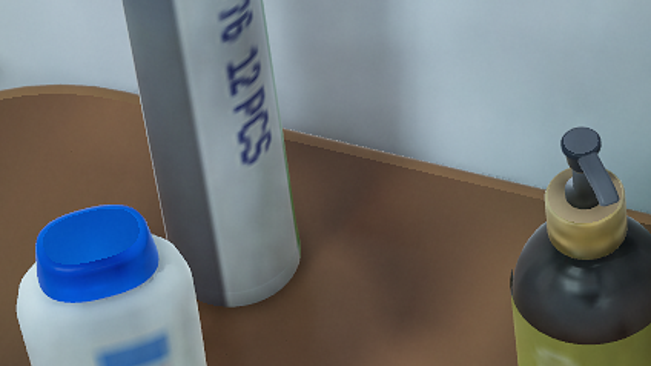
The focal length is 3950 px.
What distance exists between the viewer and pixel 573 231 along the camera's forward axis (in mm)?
1779

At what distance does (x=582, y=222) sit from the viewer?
177.5cm

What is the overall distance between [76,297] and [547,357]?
22.7cm

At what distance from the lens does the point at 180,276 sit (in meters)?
1.77

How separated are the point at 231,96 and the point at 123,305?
0.15 m

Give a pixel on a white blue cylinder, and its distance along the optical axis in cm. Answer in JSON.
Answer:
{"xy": [234, 252], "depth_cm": 195.3}

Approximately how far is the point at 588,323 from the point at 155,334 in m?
0.20

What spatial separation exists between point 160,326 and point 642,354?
0.743ft

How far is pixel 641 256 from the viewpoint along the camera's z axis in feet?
5.94

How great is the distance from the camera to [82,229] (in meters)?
1.76

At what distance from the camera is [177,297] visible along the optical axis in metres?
1.77

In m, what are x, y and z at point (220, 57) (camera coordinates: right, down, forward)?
(-0.049, -0.058, 1.844)

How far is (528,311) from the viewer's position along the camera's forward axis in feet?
5.97

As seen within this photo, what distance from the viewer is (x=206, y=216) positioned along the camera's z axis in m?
1.93

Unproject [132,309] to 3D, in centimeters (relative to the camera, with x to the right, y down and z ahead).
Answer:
(-8.6, 5.6, 176.4)
